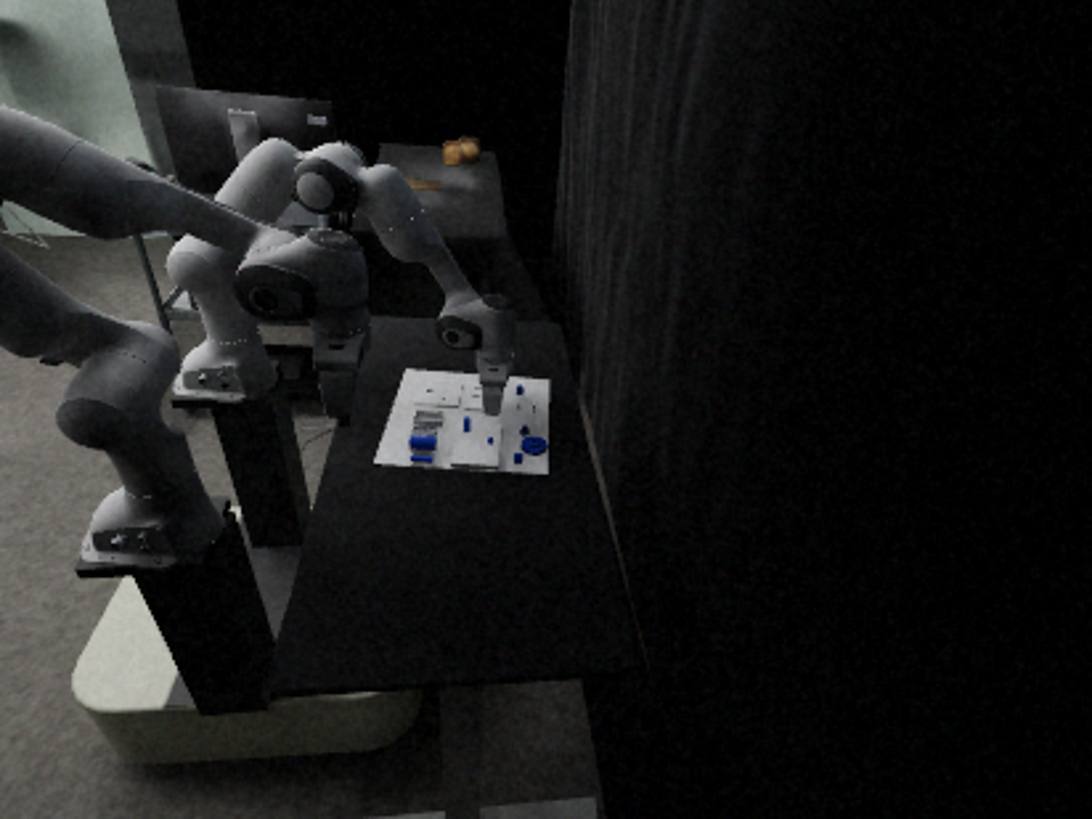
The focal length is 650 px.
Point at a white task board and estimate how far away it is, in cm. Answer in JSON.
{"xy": [425, 401], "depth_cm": 160.2}
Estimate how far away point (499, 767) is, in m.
1.725
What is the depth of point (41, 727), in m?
1.681
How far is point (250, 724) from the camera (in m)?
1.541
